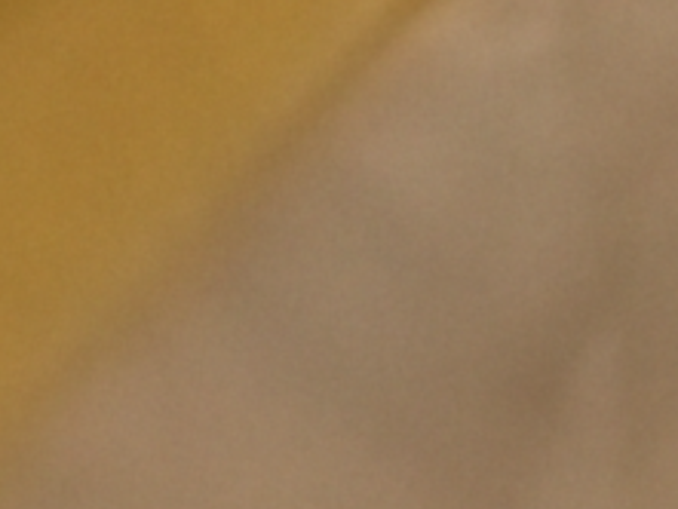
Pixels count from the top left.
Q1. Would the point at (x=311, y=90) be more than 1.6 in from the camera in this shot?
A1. yep

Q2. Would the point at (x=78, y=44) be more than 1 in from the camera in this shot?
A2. yep

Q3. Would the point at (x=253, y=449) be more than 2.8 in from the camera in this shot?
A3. yep

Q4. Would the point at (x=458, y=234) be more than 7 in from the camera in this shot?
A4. nope

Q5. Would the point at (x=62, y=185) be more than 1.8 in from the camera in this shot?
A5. yep

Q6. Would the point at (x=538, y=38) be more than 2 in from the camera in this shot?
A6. yep

